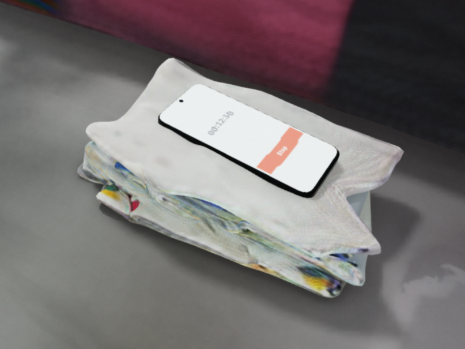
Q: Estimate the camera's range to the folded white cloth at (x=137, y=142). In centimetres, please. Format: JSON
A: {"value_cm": 49.0}
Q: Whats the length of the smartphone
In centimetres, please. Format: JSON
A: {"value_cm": 15.9}
